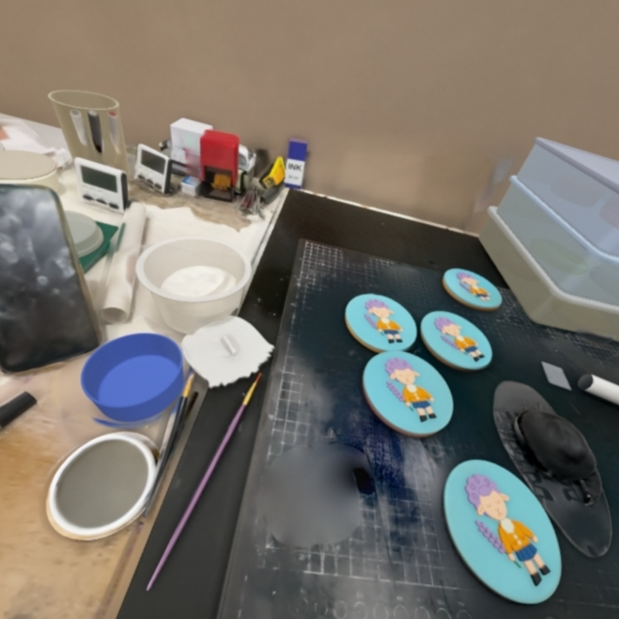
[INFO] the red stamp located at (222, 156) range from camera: 514 mm
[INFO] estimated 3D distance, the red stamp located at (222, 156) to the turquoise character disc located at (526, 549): 624 mm
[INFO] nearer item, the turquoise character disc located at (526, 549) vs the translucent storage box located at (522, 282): the turquoise character disc
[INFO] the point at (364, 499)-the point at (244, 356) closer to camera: the point at (364, 499)
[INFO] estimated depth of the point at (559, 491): 269 mm
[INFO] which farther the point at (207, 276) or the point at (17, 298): the point at (207, 276)
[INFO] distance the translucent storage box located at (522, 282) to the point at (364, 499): 458 mm
